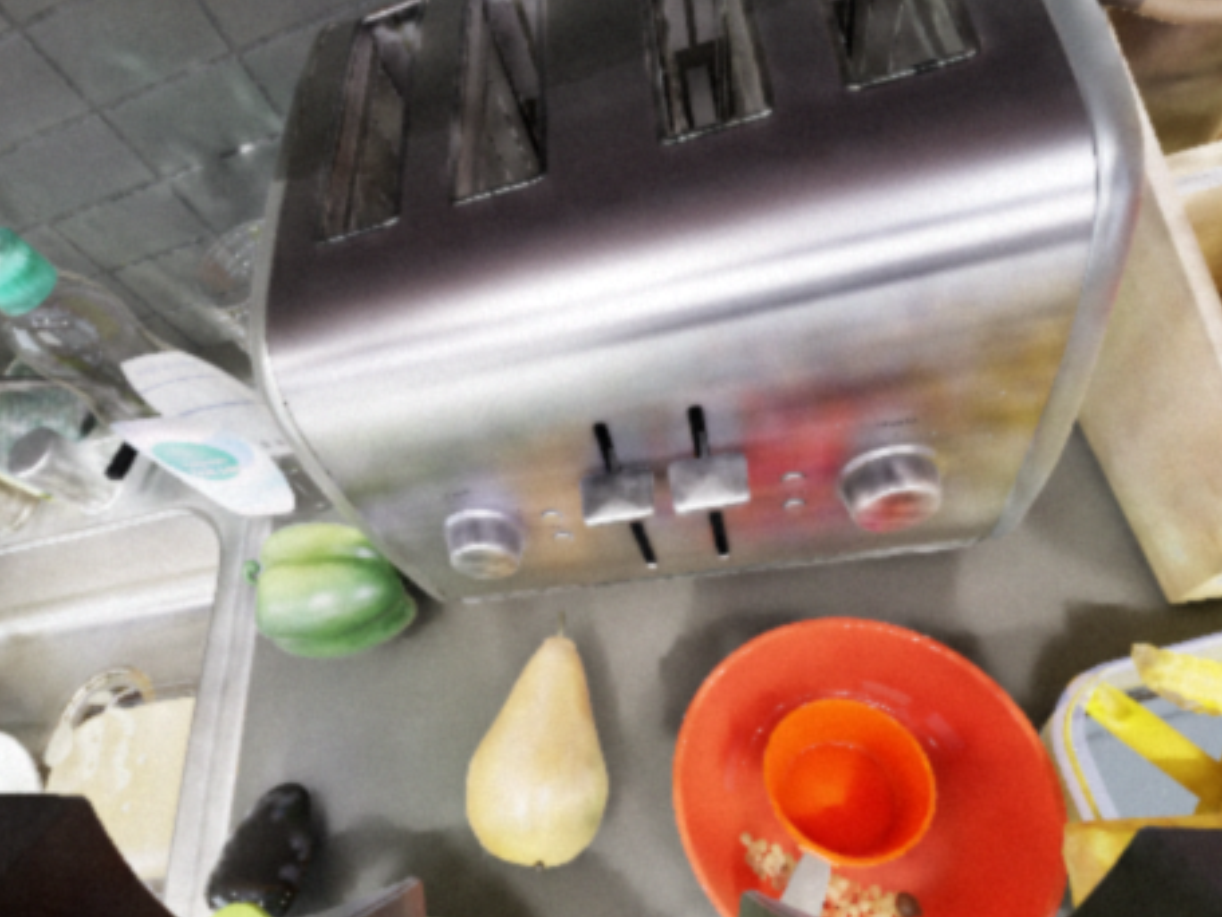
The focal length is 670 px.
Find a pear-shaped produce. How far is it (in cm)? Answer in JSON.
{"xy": [518, 811], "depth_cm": 28.8}
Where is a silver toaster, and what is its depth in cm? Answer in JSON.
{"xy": [510, 368], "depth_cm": 23.1}
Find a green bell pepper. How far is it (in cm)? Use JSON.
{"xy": [314, 596], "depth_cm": 35.2}
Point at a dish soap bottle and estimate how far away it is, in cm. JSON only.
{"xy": [213, 406], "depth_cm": 36.1}
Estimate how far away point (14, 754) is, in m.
0.61
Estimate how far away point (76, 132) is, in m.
0.41
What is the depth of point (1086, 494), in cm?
32.9
